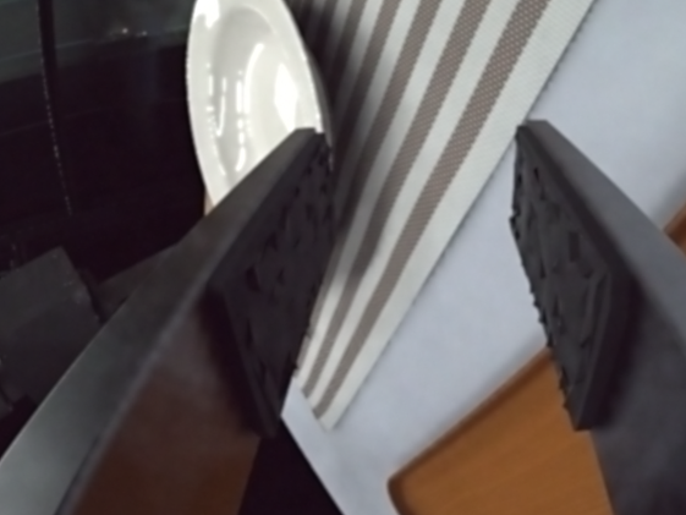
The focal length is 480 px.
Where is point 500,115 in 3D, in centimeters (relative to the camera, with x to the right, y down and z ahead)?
(5.8, -5.3, 16.8)

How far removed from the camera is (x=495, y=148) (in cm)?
17.5

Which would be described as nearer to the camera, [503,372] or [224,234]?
[224,234]

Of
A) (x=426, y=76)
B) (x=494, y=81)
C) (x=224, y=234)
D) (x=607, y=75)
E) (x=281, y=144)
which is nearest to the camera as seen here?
(x=224, y=234)

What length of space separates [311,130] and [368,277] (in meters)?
0.20

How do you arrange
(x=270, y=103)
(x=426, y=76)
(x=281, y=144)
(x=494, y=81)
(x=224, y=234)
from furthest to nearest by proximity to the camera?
(x=270, y=103) → (x=426, y=76) → (x=494, y=81) → (x=281, y=144) → (x=224, y=234)

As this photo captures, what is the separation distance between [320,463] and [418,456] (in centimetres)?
25.9

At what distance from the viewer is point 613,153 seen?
13.5cm

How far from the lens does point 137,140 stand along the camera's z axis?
1384mm

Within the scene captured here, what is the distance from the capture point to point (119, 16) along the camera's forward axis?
1.37 meters

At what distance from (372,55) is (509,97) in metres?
0.08

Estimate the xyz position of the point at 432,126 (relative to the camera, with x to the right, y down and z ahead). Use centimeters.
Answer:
(3.8, -5.7, 20.1)

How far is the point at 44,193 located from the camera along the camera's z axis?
51.63 inches

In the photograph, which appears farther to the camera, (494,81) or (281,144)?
(494,81)

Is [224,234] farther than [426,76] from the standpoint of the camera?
No

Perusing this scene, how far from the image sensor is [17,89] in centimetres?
116.9

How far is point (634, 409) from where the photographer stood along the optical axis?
0.04 meters

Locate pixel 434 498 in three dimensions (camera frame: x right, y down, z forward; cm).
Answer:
(5.9, 16.9, 30.4)

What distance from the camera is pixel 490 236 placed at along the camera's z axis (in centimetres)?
19.4

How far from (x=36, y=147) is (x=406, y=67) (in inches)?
53.55

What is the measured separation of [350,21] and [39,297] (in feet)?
0.87

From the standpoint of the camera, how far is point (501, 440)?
224 millimetres

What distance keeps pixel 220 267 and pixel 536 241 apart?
4.6 cm
